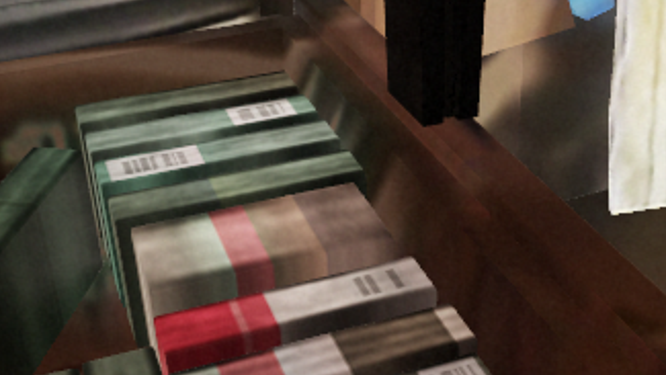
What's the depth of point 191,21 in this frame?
1.088 metres
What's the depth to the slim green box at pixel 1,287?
0.341 metres
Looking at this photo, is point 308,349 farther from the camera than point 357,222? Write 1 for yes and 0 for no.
0
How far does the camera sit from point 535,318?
0.278 metres
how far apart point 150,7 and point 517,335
0.839 metres
